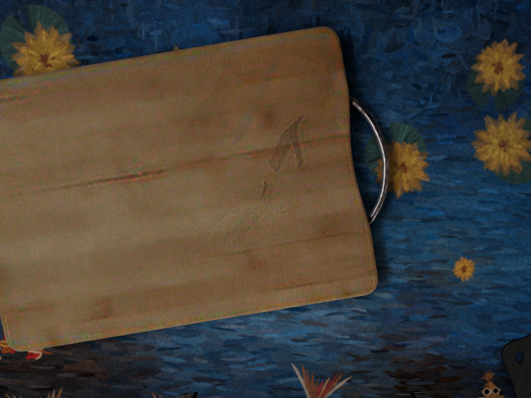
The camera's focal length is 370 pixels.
[request] Relative to my fingertips, how far to the side is the surface at <190, 22>?
[reply] The lateral shift required before the jaws line up with the surface at <190, 22> is 10.3 cm left.
[request] Which horizontal and vertical shift centers the end effector on the wooden cutting board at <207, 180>?
[reply] The alignment correction needed for the wooden cutting board in the gripper's frame is 8.6 cm left and 10.2 cm up.
[request] Should the end effector go left or right so it's aligned with the surface at <135, 41>?
[reply] Relative to the end effector, the surface at <135, 41> falls on the left.
[request] Operator question: how far should I jog the arm left/right and up/down to center on the surface at <484, 46>?
[reply] The alignment correction needed for the surface at <484, 46> in the gripper's frame is 15.7 cm right and 22.1 cm up.
[request] How far ahead of your fingertips is the wooden cutting board, counting only the way the gripper faces?
[reply] Only counting the approach direction, the wooden cutting board is forward of the fingertip plane by 13.6 cm.
[request] How far is the surface at <135, 41> displaced vertically from the end effector's aim, in the end effector frame?
[reply] In the wrist view, the vertical jog that puts the tool tip in line with the surface at <135, 41> is 22.4 cm up.
